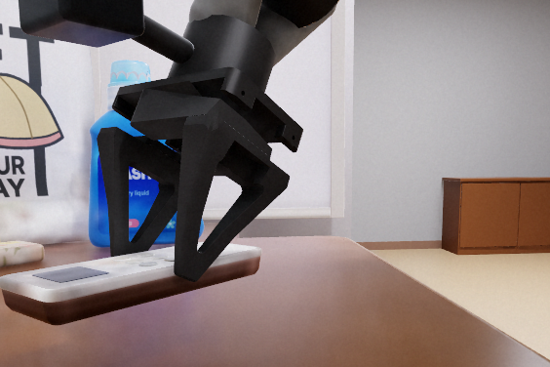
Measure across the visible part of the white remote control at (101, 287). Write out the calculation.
Actual span ~ 13.4 cm
Edges: (5, 304), (260, 261)
Apparent span = sqrt((260 - 5)**2 + (304 - 261)**2) = 259 px
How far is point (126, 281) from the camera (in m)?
0.237
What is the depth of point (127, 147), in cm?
29.6
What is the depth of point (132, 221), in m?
0.668
